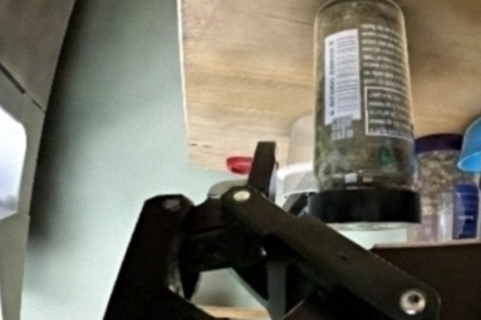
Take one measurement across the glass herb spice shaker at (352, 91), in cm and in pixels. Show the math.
Physical span ≈ 4.3 cm
Edges: (314, 93), (410, 90)
Span in the image = sqrt((410 - 314)^2 + (93 - 90)^2) = 96 px
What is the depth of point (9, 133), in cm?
41.2
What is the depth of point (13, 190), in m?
0.398
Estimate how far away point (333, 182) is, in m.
0.161
